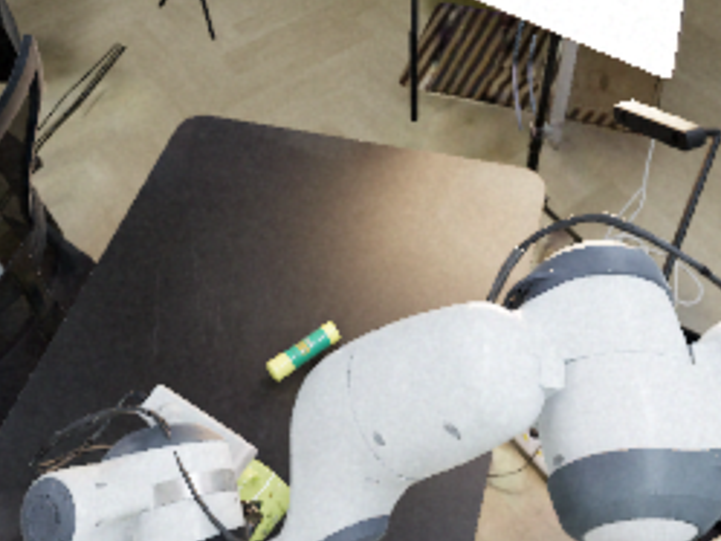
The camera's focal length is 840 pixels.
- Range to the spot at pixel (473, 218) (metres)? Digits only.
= 1.42
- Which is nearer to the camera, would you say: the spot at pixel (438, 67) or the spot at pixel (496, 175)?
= spot at pixel (496, 175)
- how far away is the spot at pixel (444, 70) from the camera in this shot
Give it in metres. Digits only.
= 2.71
